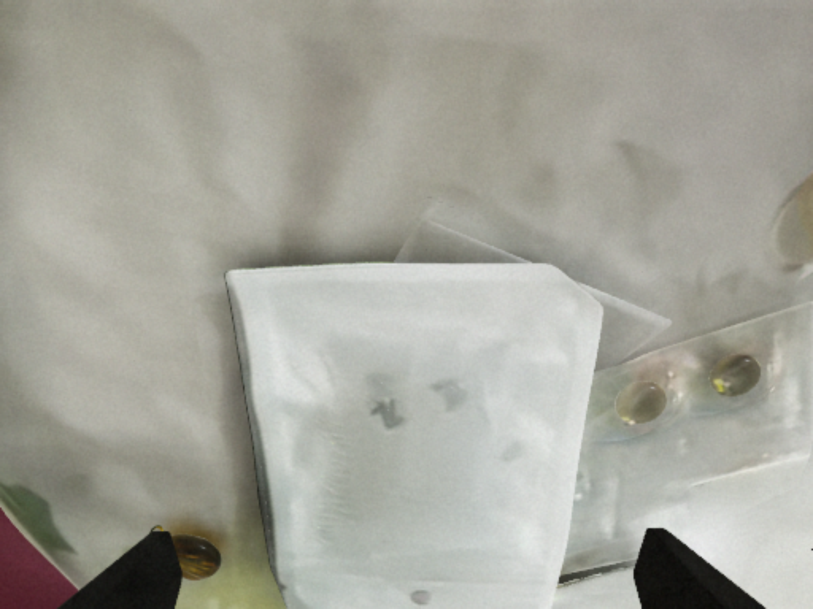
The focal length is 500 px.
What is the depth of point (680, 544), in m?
0.085
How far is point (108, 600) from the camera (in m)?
0.076
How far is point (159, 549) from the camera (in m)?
0.091
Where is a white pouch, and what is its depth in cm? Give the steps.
Location: (440, 413)
Endpoints: (251, 435), (582, 435)
Size in pixels = 582 - 251 = 331 px
Physical size ≈ 7.5 cm
Depth = focal length * physical size / size in pixels = 500 * 7.5 / 331 = 11.3 cm
